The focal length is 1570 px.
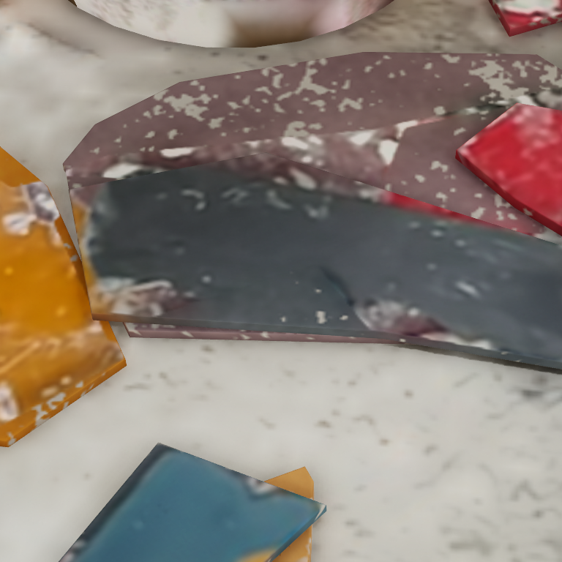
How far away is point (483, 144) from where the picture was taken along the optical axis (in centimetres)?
49.8

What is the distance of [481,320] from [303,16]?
5.18 inches

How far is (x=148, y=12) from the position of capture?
52.8 cm

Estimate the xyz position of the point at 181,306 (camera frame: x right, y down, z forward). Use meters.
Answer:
(-0.029, 0.008, 0.466)

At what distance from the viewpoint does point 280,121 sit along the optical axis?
513 mm

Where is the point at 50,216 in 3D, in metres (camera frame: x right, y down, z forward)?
(-0.073, -0.020, 0.493)

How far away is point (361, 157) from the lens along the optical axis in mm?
503

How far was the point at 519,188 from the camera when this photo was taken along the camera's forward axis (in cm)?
48.7

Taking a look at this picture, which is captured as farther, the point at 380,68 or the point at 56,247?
the point at 380,68

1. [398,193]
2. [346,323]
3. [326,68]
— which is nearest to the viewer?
[346,323]

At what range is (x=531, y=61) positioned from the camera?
525 millimetres

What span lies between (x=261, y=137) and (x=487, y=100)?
76 mm

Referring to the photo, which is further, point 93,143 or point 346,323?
point 93,143

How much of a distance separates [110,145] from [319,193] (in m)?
0.072

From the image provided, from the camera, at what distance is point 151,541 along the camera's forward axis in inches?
16.43

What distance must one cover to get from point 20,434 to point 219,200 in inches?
3.81

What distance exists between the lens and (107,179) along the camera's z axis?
0.501 meters
